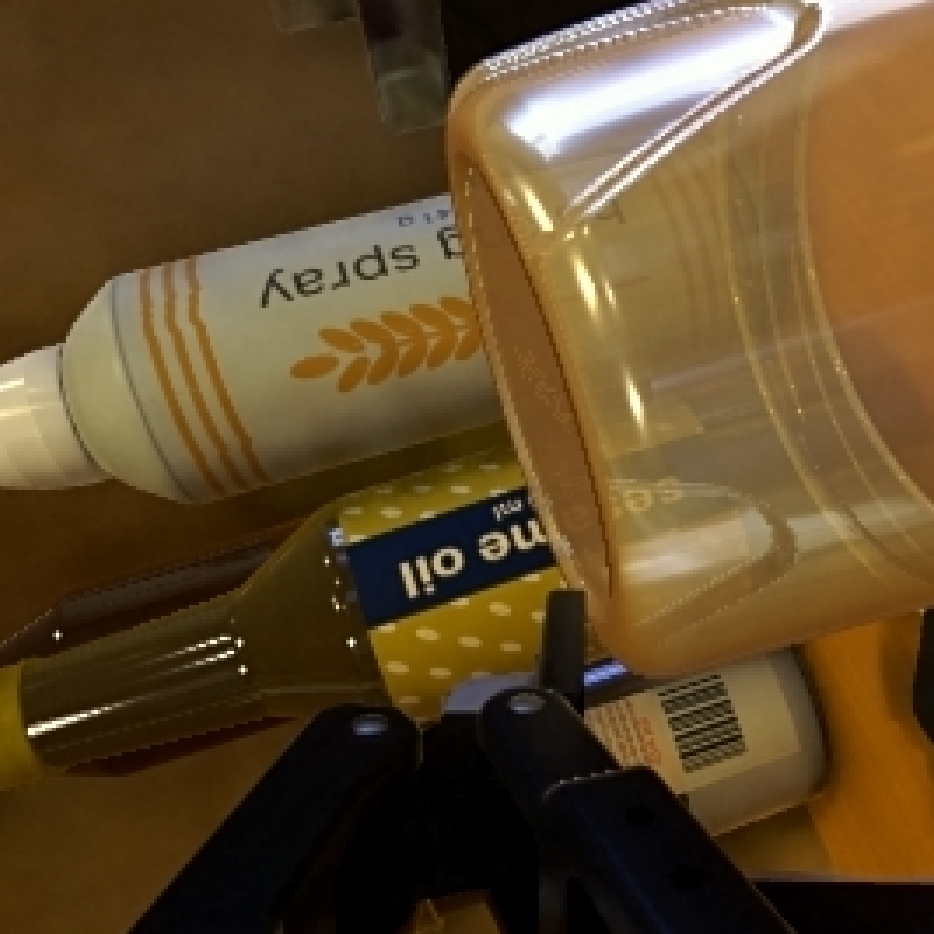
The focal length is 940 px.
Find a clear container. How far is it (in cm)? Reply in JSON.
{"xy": [841, 365], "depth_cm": 10.4}
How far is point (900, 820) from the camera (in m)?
0.256
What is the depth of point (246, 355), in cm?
19.9
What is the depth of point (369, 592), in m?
0.221
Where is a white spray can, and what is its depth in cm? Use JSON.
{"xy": [204, 337], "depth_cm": 19.9}
